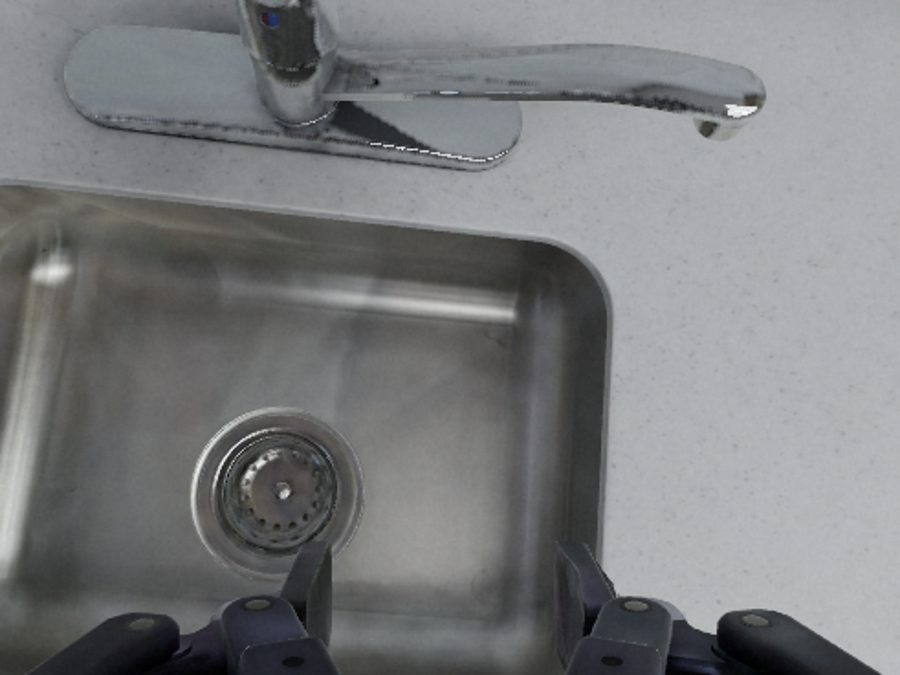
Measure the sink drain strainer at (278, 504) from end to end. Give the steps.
Physical span ≈ 8.1 cm
Endpoints: (278, 433), (278, 550)
Span in the image = 550 − 433 = 117 px
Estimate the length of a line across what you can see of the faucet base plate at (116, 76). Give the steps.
Physical span ≈ 25.4 cm
Endpoints: (64, 70), (522, 122)
Span in the image = √((522 − 64)² + (122 − 70)²) = 461 px
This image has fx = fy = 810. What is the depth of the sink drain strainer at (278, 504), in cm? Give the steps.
Distance from the camera = focal length × physical span ÷ span in the image = 810 × 8.1 ÷ 117 = 56.1 cm
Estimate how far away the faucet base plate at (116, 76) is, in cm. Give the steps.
Distance from the camera = focal length × physical span ÷ span in the image = 810 × 25.4 ÷ 461 = 44.6 cm
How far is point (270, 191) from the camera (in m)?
0.449
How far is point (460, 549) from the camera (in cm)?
56.9
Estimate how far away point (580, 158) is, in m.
0.468
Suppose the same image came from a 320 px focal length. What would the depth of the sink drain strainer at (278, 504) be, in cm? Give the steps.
Distance from the camera = focal length × physical span ÷ span in the image = 320 × 8.1 ÷ 117 = 22.2 cm
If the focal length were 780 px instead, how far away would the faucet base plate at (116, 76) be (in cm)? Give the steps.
Distance from the camera = focal length × physical span ÷ span in the image = 780 × 25.4 ÷ 461 = 43.0 cm
